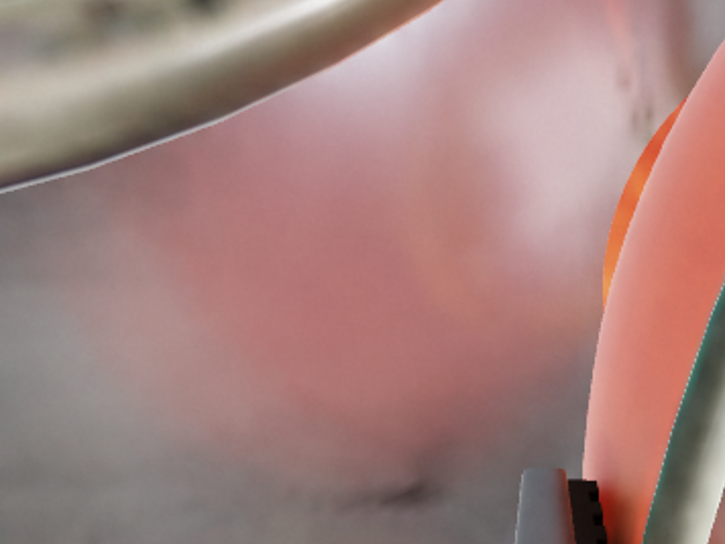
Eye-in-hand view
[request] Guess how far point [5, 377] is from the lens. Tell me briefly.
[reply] Point [5, 377] has a depth from the camera of 6.2 inches.
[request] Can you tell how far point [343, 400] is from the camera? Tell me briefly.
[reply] Point [343, 400] appears at a camera distance of 7.3 inches.
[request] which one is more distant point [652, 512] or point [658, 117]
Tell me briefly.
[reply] When point [652, 512] and point [658, 117] are compared by camera distance, the farther is point [658, 117].
